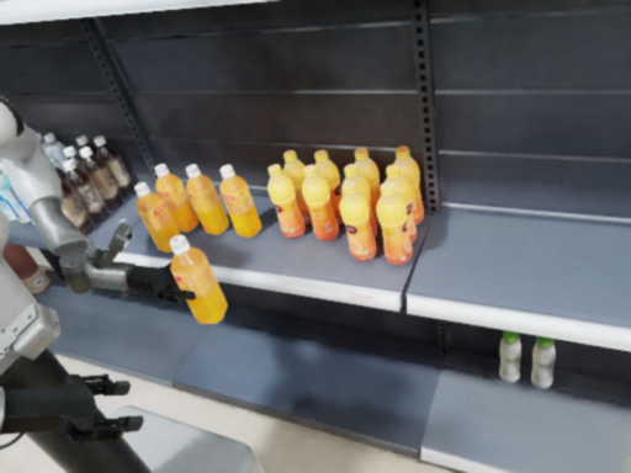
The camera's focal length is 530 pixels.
Which is further off, the dark bottle seen at column 123, row 186 or the white capped juice bottle seen at column 199, row 194?
The dark bottle.

What is the depth value of the yellow capped orange juice bottle seen at column 290, row 217? [metres]
1.34 metres.

How far back from the lens is the small white bottle seen at column 512, row 351? [metres]
1.48 metres.

At what distance from the camera does point column 332, row 345 appear? [metres]
1.83 metres.

Is it the case that point column 556, row 226 lies farther from the camera than point column 491, row 52?
Yes.

